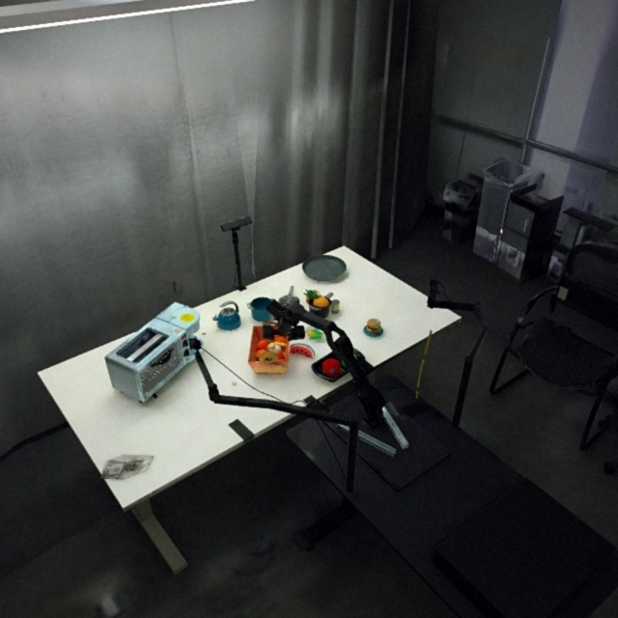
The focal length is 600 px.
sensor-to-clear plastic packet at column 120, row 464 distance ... 2.30 m.
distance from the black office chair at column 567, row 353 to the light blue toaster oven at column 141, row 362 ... 2.28 m.
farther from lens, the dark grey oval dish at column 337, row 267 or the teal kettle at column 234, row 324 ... The dark grey oval dish.
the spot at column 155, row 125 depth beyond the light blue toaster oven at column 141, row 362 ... 0.53 m.
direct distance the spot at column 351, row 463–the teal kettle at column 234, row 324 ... 1.07 m.
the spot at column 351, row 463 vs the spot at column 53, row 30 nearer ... The spot at column 351, row 463.
